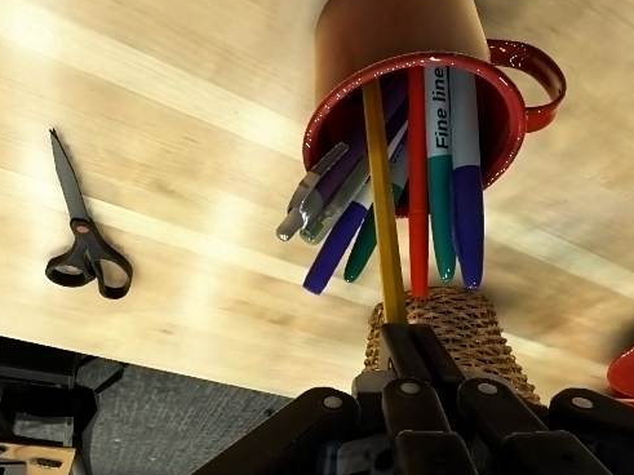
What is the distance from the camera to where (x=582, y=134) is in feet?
1.106

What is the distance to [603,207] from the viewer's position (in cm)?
39.3

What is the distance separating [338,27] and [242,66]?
0.072 m

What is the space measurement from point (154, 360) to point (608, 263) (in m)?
0.470

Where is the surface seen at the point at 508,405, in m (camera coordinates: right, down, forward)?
(0.040, 0.037, 0.113)

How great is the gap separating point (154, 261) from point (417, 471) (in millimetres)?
378

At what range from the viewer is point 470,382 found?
121 mm

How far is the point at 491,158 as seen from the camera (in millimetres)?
241

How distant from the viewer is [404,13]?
0.714 feet

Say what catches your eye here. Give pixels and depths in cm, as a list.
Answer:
- yellow pencil (382,202): 19.3 cm
- red mug (391,31): 21.2 cm

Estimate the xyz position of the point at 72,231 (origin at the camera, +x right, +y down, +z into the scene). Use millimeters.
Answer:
(-187, -3, 375)

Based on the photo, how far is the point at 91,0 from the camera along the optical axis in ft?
0.826

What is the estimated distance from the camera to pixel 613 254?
0.441m

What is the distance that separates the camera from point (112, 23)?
0.859 ft
